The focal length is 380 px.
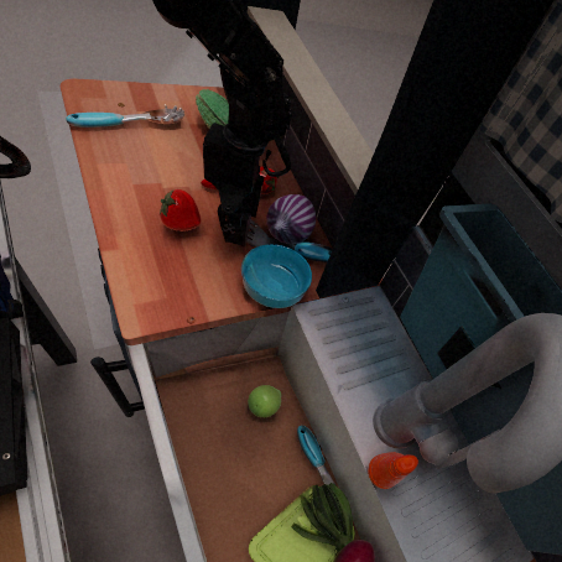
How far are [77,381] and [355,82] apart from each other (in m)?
1.73

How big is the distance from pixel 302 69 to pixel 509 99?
25.5 centimetres

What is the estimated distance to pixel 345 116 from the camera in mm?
410

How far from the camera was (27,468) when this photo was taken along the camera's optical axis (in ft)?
0.98

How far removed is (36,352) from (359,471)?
0.81m

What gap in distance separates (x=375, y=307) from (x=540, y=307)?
199 mm

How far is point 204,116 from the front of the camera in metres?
0.54

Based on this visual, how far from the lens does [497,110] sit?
0.26 m

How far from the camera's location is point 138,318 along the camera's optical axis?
38.0cm

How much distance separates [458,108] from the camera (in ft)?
0.88

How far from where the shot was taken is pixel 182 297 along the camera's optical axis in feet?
1.32

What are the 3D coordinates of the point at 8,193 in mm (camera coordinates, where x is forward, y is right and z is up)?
(1147, -666, 201)

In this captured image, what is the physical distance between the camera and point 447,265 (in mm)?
273

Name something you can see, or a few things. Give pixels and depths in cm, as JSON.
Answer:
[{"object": "tap spout", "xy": [555, 375], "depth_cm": 14.5}, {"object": "blue bowl", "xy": [269, 264], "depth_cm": 44.0}, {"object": "red strawberry", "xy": [176, 209], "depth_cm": 41.9}, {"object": "tap lever", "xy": [437, 445], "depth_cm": 27.6}]

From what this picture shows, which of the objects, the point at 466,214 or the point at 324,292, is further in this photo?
the point at 324,292

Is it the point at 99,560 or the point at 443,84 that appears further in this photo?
the point at 99,560

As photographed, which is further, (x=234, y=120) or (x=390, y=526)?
(x=234, y=120)

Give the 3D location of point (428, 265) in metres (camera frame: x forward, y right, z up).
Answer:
(0.297, 0.123, 0.012)
